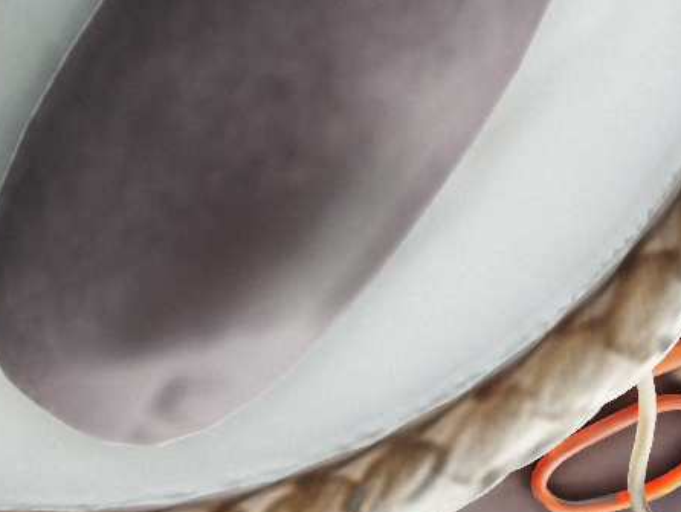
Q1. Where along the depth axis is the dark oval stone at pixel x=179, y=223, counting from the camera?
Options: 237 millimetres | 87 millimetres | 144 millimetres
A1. 144 millimetres

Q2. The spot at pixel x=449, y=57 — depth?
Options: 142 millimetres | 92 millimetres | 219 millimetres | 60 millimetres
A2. 142 millimetres

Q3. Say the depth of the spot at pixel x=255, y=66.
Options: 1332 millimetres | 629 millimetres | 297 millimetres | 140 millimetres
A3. 140 millimetres

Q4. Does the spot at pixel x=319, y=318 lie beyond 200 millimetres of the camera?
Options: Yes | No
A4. No

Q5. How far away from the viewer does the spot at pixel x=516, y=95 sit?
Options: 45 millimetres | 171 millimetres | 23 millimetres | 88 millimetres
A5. 171 millimetres

